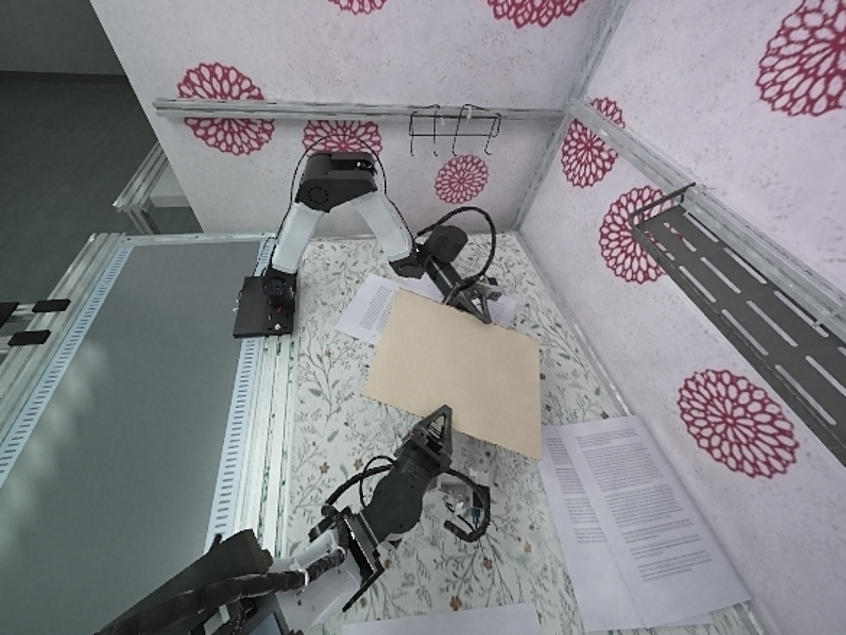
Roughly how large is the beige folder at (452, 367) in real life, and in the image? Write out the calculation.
Real size: about 31.1 cm
Edge pixels: (380, 341), (540, 400)
Size in pixels = sqrt((540 - 380)^2 + (400 - 341)^2) = 171 px
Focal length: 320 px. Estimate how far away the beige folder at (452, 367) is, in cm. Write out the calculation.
Depth = focal length * real size / size in pixels = 320 * 31.1 / 171 = 58.2 cm
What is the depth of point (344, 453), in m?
0.619
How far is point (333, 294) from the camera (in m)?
0.871
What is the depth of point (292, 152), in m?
0.856
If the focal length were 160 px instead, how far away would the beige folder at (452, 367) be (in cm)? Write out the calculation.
Depth = focal length * real size / size in pixels = 160 * 31.1 / 171 = 29.1 cm
